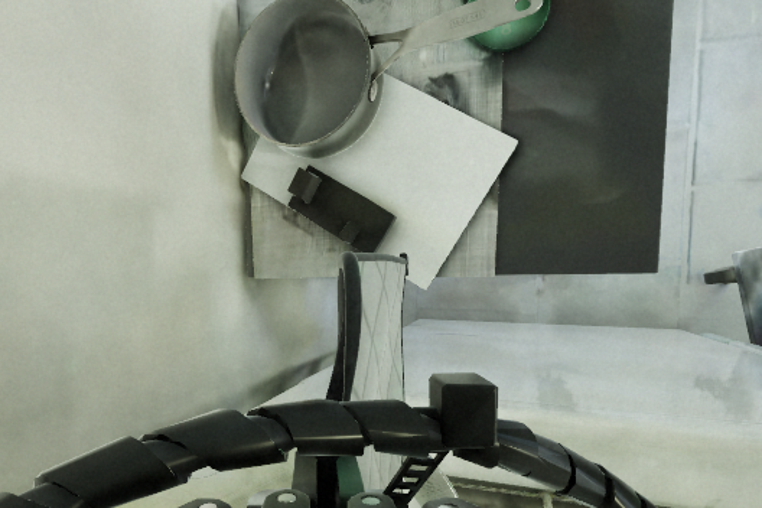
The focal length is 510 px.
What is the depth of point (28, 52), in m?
0.40
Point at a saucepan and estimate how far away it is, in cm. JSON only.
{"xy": [298, 87], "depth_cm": 66.3}
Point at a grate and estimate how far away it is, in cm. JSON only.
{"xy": [546, 495], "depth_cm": 46.0}
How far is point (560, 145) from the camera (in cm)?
58.1
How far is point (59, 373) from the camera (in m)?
0.44
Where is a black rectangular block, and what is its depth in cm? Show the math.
Location: (354, 225)
Edge pixels: (291, 181), (385, 237)
Span in pixels = √((385 - 291)² + (237 - 181)²) = 109 px
Actual span ≈ 13.4 cm
Depth = focal length · actual span / span in pixels = 510 · 13.4 / 109 = 62.7 cm
